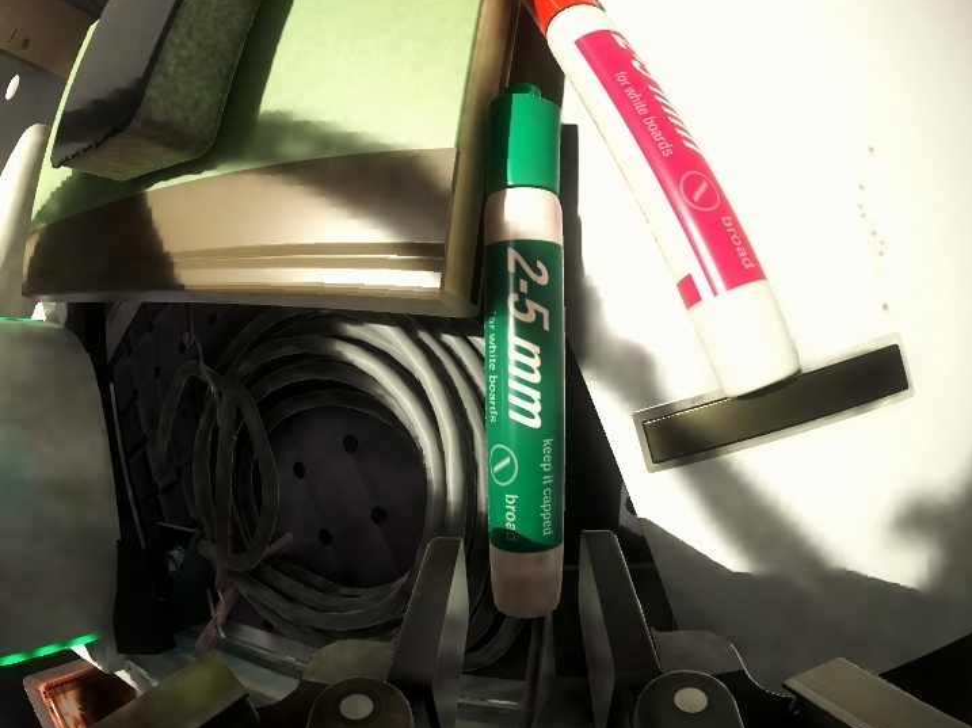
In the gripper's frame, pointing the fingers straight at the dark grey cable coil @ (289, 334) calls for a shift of 8 cm to the left and 4 cm up.
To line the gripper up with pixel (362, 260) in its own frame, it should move 3 cm to the left and 6 cm up.
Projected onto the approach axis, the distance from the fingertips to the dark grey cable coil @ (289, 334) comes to 6 cm.
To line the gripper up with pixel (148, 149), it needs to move 9 cm to the left.
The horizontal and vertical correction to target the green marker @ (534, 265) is 0 cm to the right and 6 cm up.
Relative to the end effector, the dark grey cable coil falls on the left.
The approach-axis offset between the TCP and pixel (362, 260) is 1 cm.
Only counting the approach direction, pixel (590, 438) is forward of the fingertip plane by 4 cm.
